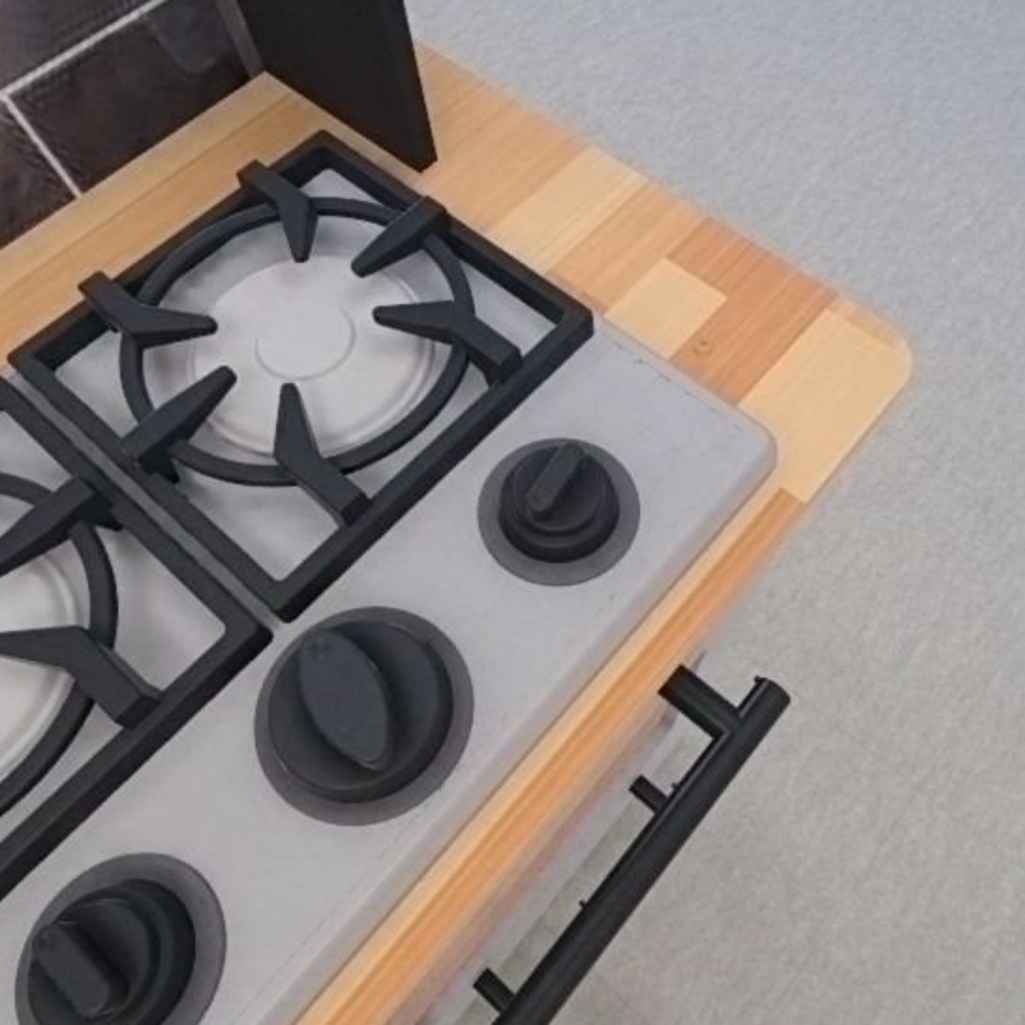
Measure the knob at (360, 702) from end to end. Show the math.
True span ≈ 4.7 cm
Edges: (360, 619), (360, 803)
Span in pixels = 803 - 619 = 184 px
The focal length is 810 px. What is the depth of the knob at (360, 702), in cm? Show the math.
Depth = focal length · true span / span in pixels = 810 · 4.7 / 184 = 20.7 cm
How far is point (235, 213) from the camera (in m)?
0.283
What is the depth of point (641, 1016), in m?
0.659
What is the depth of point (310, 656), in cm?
20.3
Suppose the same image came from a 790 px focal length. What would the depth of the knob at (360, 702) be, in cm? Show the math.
Depth = focal length · true span / span in pixels = 790 · 4.7 / 184 = 20.2 cm
